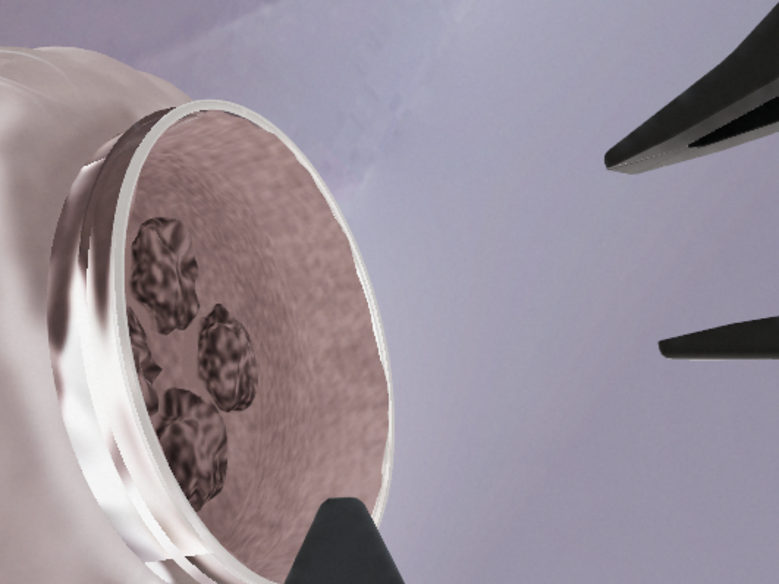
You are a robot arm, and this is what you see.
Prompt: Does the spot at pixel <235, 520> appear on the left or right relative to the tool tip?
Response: left

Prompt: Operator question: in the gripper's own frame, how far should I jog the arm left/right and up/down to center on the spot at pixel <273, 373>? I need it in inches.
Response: left by 0.6 inches, then down by 2.3 inches

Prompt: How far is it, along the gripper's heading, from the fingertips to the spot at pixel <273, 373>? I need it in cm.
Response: 11.6 centimeters

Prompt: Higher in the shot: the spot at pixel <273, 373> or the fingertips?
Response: the spot at pixel <273, 373>

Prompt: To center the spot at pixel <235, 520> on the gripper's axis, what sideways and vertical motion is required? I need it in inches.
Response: left by 0.9 inches, then down by 2.9 inches

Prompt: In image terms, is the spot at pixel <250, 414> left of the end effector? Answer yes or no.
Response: yes

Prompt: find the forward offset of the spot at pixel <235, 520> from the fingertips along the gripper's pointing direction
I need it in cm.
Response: 8.0 centimeters

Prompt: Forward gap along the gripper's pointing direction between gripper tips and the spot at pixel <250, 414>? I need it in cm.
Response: 10.7 centimeters

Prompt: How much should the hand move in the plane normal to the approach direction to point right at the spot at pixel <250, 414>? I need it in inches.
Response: left by 0.9 inches, then down by 2.5 inches

